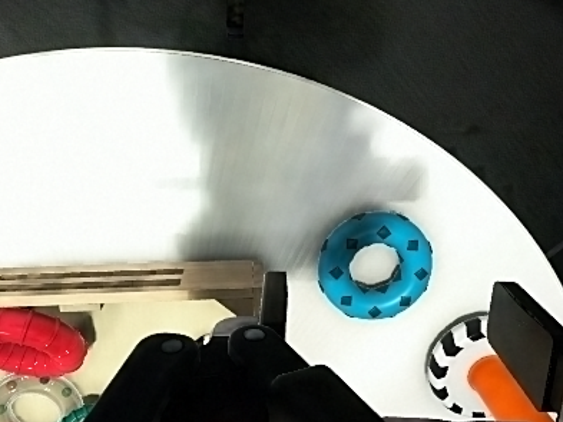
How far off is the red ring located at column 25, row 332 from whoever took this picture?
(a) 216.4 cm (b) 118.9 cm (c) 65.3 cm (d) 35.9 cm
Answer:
(d)
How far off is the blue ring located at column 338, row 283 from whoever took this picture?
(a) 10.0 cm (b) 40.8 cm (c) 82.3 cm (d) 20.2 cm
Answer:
(b)
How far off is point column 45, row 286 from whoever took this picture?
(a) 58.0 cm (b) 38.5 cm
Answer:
(b)
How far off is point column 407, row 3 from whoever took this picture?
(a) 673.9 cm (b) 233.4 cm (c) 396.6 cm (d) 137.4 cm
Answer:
(d)
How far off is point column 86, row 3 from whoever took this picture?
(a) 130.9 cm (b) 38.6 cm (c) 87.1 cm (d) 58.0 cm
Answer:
(a)
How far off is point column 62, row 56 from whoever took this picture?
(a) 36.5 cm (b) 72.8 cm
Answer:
(a)
